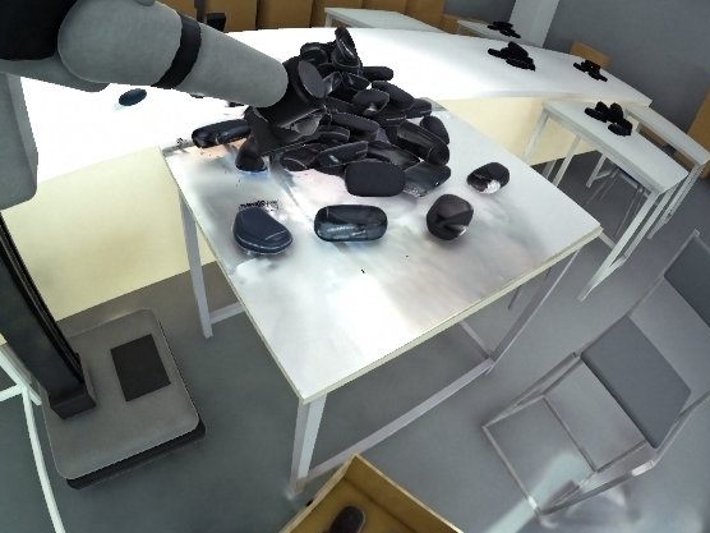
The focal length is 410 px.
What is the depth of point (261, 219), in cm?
70.0
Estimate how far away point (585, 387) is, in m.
1.580
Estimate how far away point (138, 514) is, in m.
0.975
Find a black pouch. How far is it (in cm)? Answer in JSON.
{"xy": [373, 174], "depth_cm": 83.7}
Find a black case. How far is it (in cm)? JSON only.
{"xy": [353, 219], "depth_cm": 74.1}
